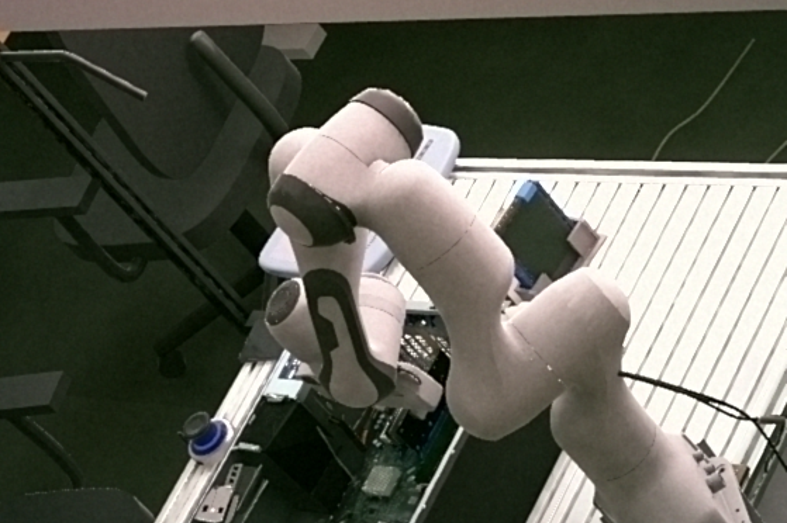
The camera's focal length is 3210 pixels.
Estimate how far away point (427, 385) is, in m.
4.289
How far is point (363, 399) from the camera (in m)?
4.151
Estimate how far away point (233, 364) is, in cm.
630.4
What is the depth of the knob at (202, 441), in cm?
501.6
